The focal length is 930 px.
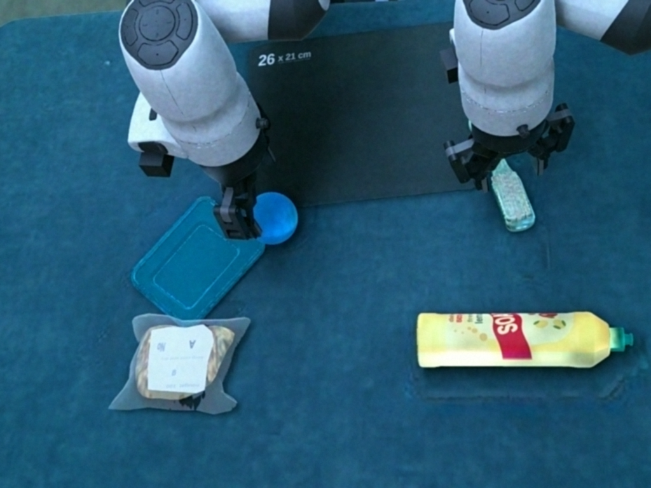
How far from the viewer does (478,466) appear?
3.267 feet

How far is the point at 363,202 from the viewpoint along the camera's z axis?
3.761 ft

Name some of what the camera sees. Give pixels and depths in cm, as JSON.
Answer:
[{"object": "light green brush", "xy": [515, 193], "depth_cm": 108.7}, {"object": "yellow bottle", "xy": [587, 329], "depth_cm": 97.1}]

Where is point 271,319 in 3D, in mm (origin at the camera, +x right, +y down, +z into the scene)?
(-65, 90, 1109)

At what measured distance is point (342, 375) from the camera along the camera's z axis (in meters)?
1.064

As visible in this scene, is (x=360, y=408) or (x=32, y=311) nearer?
(x=360, y=408)

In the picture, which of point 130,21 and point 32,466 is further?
point 32,466

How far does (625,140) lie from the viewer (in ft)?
3.647

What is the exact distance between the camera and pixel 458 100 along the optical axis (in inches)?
46.23

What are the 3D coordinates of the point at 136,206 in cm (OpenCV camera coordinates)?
(-24.5, -4.8, 120.7)

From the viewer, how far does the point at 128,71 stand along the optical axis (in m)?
1.297

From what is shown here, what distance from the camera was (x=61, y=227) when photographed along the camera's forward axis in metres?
1.217

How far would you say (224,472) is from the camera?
3.433 ft

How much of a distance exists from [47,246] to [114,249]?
0.094 m

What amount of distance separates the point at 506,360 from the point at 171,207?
1.546ft

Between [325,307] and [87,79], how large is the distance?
0.496 m

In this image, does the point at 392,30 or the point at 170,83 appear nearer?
the point at 170,83

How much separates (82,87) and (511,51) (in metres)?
0.724
